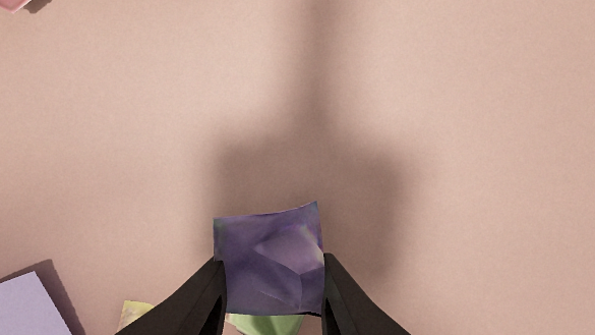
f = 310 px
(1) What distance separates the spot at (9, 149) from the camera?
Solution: 167 mm.
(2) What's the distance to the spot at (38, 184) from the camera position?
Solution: 167 mm.
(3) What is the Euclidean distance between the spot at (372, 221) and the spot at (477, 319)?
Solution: 74 mm.
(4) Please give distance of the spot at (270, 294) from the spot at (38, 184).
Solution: 153 mm.
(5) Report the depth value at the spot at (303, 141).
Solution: 155 mm.
